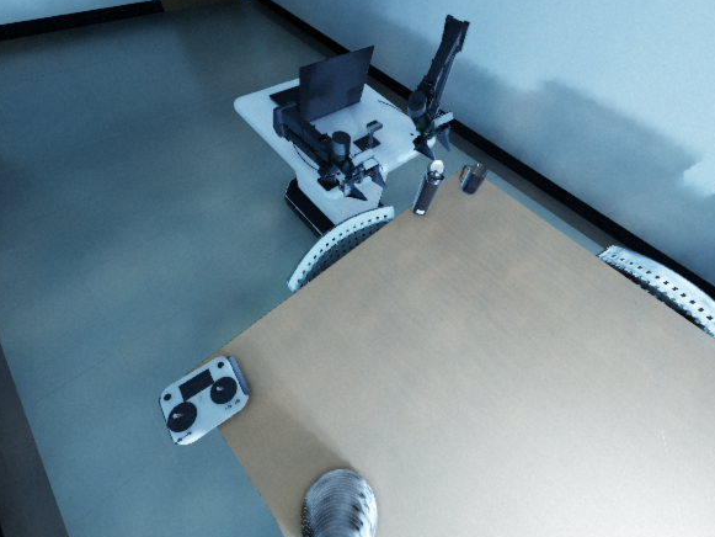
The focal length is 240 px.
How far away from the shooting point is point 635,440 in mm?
634

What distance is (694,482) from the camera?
59.5cm

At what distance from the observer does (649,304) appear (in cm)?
82.5

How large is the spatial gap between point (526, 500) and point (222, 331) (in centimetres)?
149.9

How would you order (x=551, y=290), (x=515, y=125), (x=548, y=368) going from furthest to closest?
1. (x=515, y=125)
2. (x=551, y=290)
3. (x=548, y=368)

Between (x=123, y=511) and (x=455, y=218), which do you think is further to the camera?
(x=123, y=511)

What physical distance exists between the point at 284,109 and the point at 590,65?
2.012 m

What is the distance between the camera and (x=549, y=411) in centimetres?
66.0

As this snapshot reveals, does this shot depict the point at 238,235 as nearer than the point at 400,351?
No

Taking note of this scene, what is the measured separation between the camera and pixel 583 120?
5.457 ft

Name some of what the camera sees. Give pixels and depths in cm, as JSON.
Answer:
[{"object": "laptop", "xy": [324, 80], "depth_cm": 103.3}, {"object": "chair", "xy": [684, 287], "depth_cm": 81.6}, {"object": "radio controller", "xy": [218, 391], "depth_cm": 61.9}, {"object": "dark insulated bottle", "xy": [420, 209], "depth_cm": 93.1}, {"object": "dark cup", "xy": [476, 170], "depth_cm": 100.1}, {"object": "jug", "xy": [336, 509], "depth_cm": 45.7}]

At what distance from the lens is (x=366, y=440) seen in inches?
24.37

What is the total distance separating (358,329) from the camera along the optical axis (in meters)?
0.747

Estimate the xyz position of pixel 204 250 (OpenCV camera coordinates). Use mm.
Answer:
(-1014, -124, 1699)

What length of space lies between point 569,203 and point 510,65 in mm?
1218

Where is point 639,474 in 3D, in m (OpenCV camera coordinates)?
(0.747, 0.542, 0.599)

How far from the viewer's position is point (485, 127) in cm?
220.2

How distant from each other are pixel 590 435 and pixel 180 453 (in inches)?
64.22
